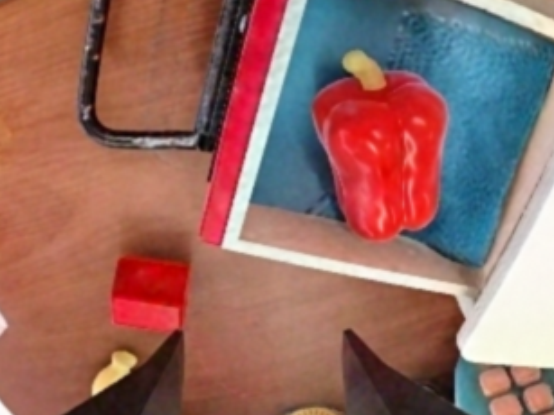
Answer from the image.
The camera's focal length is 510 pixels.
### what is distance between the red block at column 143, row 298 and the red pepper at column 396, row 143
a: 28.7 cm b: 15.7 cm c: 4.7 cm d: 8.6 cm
b

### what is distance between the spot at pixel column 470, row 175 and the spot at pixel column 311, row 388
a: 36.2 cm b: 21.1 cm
b

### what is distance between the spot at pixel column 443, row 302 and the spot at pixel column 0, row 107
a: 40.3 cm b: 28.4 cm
b

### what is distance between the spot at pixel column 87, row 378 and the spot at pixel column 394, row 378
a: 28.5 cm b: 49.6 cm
a

